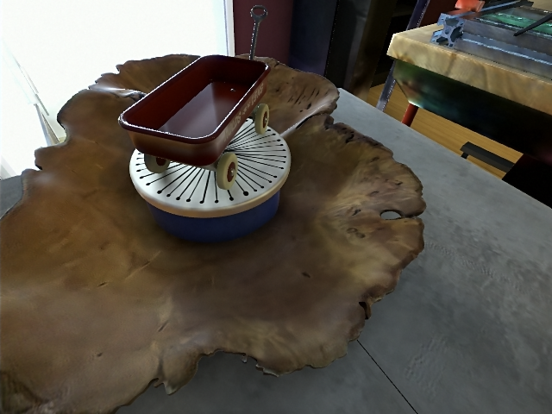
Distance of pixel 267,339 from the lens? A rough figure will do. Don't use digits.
ten centimetres
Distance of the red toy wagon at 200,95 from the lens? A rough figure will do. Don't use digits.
eighteen centimetres
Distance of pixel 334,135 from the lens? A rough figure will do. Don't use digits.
twenty-one centimetres
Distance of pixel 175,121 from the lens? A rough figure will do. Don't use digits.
sixteen centimetres
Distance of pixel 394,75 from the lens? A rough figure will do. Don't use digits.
forty-eight centimetres
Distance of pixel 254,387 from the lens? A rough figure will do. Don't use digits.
thirteen centimetres
